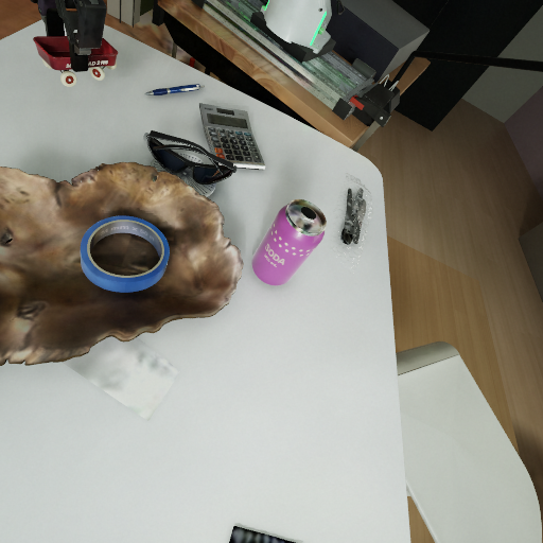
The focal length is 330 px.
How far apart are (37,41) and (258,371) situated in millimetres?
526

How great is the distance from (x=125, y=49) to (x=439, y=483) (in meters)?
1.03

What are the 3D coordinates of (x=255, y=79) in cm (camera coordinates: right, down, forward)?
(-4.1, -48.2, 81.6)

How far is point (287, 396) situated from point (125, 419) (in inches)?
7.10

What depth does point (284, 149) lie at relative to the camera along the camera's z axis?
2.240 feet

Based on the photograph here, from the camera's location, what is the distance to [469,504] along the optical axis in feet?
1.97

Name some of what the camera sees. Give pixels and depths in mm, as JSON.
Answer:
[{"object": "purple soda can", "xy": [296, 232], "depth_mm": 385}, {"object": "red toy wagon", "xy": [55, 49], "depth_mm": 459}, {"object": "dark glasses", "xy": [212, 176], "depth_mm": 526}, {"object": "blue tape roll", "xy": [86, 263], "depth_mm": 342}, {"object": "silver calculator", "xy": [224, 132], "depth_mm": 605}, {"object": "pen", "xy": [176, 89], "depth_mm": 634}]

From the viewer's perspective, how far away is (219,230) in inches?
16.97

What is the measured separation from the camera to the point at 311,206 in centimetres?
41.7

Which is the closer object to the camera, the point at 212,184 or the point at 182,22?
the point at 212,184

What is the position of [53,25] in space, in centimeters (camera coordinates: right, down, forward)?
(-29.5, -33.2, 44.0)

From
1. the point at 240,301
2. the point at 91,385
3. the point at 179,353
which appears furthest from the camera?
the point at 240,301

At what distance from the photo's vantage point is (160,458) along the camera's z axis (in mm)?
314

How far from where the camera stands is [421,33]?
1276mm

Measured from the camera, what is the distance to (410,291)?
174.9 centimetres

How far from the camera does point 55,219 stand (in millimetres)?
375

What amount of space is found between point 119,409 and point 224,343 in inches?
5.16

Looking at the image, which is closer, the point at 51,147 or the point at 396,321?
the point at 51,147
